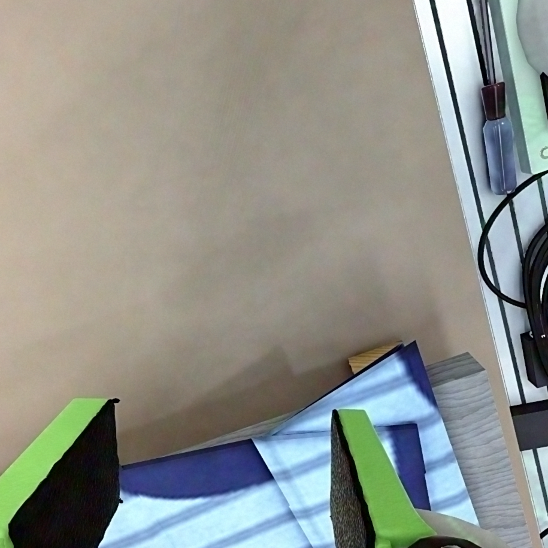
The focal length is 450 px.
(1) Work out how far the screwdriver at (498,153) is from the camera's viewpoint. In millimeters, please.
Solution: ~408 millimeters.
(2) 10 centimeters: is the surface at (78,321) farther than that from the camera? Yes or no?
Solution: Yes.
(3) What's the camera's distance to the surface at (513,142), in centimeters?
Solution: ~42.7 centimeters.
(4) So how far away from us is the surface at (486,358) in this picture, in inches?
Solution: ~12.8 inches.
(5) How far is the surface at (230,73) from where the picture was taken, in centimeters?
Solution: ~26.4 centimeters.
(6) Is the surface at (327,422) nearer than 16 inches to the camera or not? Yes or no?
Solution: Yes.
